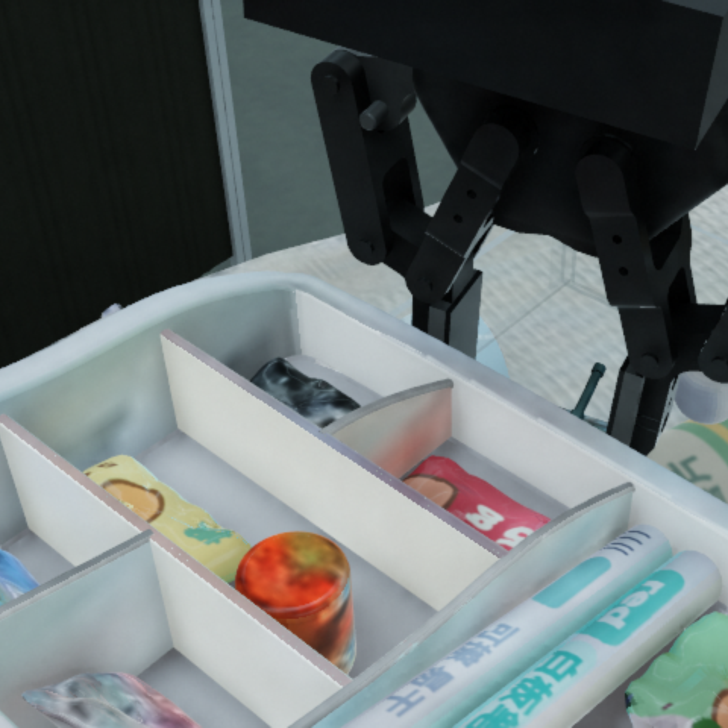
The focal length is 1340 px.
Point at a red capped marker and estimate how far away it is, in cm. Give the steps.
Location: (590, 666)
Edges: (573, 632), (616, 688)
Size in pixels = √((616 - 573)² + (688 - 632)²) = 71 px
Real size ≈ 1.5 cm
Depth = focal length · real size / size in pixels = 1340 · 1.5 / 71 = 28.3 cm
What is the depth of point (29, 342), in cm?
147.8
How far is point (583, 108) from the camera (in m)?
0.237
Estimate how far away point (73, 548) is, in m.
0.317
